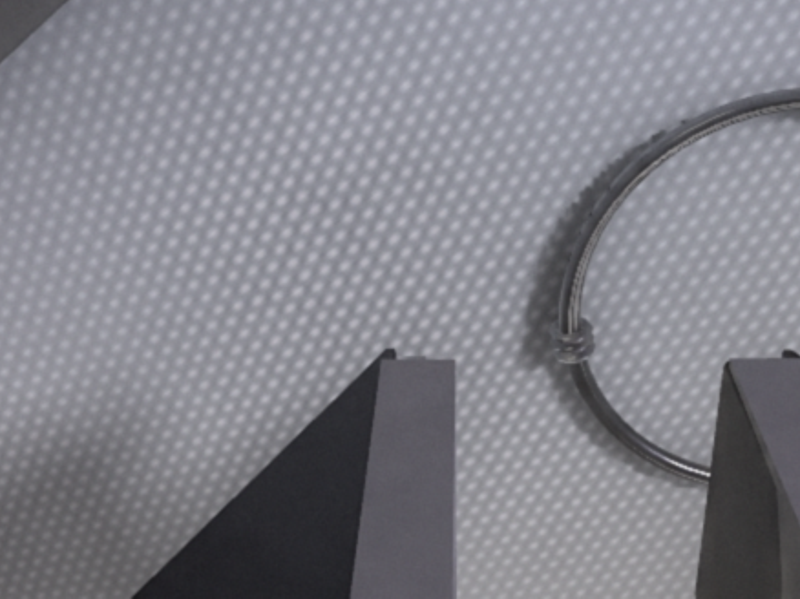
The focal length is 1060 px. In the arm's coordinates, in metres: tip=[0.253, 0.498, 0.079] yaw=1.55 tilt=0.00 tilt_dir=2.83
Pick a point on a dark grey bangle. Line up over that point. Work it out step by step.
Dark grey bangle: pixel (572, 349)
Where the gripper would land: (551, 283)
Offset right in the picture ~ 0.003 m
Offset up in the picture ~ -0.006 m
Picture right, in the arm's axes = (cos(yaw), sin(yaw)) = (cos(1.55), sin(1.55)) = (0.021, 1.000)
Picture up, in the arm's axes = (-sin(yaw), cos(yaw)) = (-1.000, 0.021)
Move = offset right * picture right + offset up * picture up = 0.003 * (0.021, 1.000) + (-0.006) * (-1.000, 0.021) = (0.006, 0.003) m
Goal = tip + move = (0.253, 0.498) + (0.006, 0.003) = (0.259, 0.501) m
Distance to move = sqrt(0.006**2 + 0.003**2) = 0.007 m
Lined up before the move (within 0.02 m)? 0.007 < 0.02, so yes
